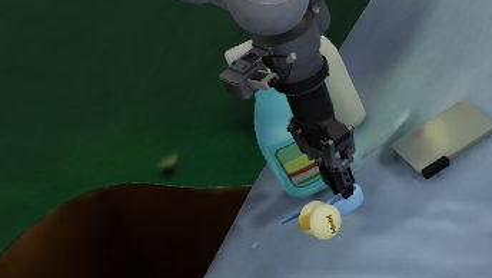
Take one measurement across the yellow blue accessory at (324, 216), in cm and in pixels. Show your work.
Actual size ≈ 8.9 cm
Opposite edges: (304, 232), (361, 189)
Apparent size = √((361 − 304)² + (232 − 189)²) = 71 px
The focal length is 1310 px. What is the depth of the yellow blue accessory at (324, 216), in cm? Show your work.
Distance = focal length × actual size / apparent size = 1310 × 8.9 / 71 = 164.2 cm
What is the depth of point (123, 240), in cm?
235.5
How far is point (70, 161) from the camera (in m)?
3.443
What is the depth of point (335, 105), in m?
1.862
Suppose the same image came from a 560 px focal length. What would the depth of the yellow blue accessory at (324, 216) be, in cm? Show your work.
Distance = focal length × actual size / apparent size = 560 × 8.9 / 71 = 70.2 cm
